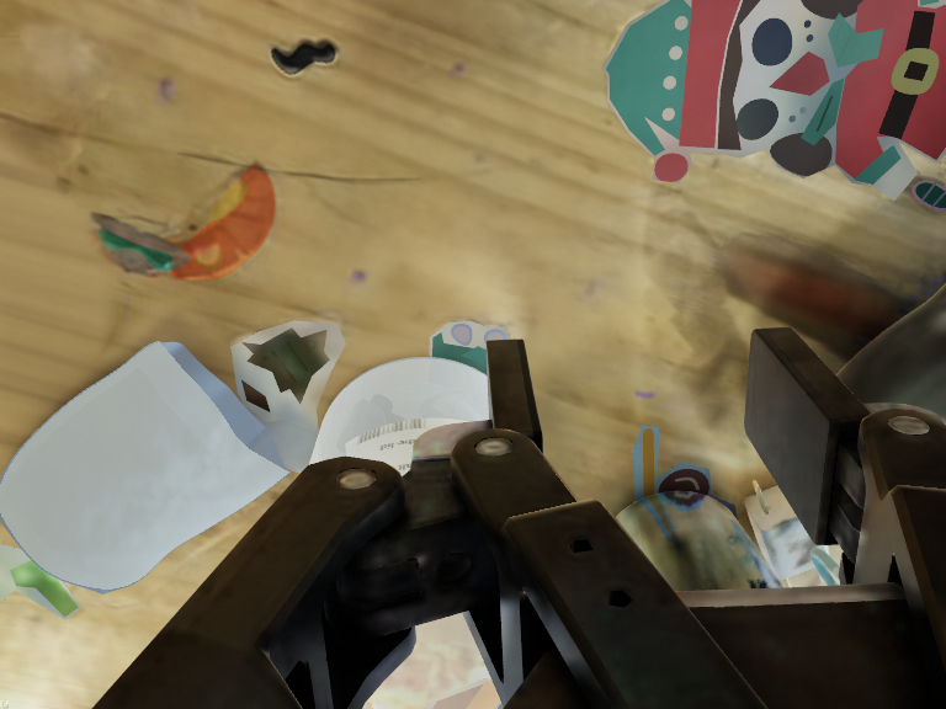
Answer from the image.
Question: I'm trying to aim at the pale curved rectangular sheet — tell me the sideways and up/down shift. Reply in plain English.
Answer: The in-plane displacement between the gripper axis and the pale curved rectangular sheet amounts to 172 mm left and 114 mm down.

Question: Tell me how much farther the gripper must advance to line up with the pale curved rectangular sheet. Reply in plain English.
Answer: The axial distance from the jaws to the pale curved rectangular sheet is 158 mm.

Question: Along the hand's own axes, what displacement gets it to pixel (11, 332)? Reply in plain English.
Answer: In the end effector's own frame, reaching pixel (11, 332) takes a move of 199 mm left, 59 mm down and 172 mm forward.

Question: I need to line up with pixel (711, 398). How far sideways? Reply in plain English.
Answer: The off-center distance of pixel (711, 398) from the gripper centerline is 75 mm right.

